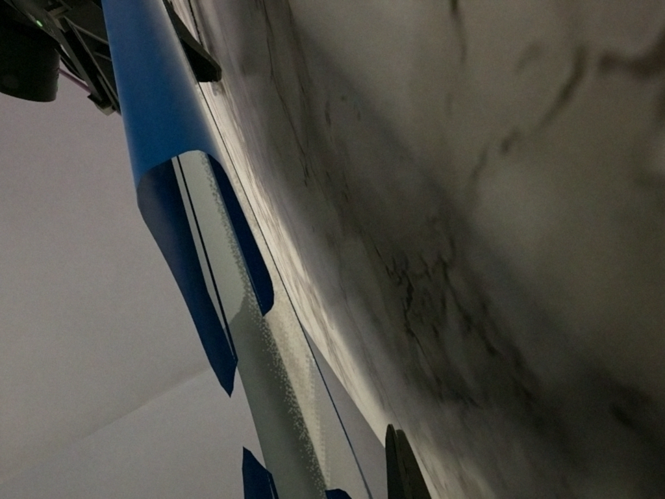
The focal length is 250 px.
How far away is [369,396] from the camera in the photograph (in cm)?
20.9

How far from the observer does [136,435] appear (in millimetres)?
491

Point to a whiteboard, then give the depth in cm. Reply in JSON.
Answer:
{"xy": [317, 462], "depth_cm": 3.0}

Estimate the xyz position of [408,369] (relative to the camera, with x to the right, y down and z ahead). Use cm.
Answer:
(3.4, 5.4, 11.2)

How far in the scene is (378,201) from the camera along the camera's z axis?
80 mm

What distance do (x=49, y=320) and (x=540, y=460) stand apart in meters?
0.789

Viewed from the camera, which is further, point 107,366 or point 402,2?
point 107,366

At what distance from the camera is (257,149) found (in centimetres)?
22.8

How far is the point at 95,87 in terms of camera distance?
8.63 inches

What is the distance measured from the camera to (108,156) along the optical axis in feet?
1.722

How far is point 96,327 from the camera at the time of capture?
0.545 metres

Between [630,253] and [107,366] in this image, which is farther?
[107,366]

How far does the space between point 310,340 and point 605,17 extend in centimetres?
60.6

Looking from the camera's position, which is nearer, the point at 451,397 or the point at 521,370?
the point at 521,370

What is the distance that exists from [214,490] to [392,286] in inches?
16.27

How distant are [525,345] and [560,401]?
0.038ft

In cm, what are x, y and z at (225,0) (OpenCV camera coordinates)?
(-6.1, -14.2, 14.3)

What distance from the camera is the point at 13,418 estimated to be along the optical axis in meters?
0.514
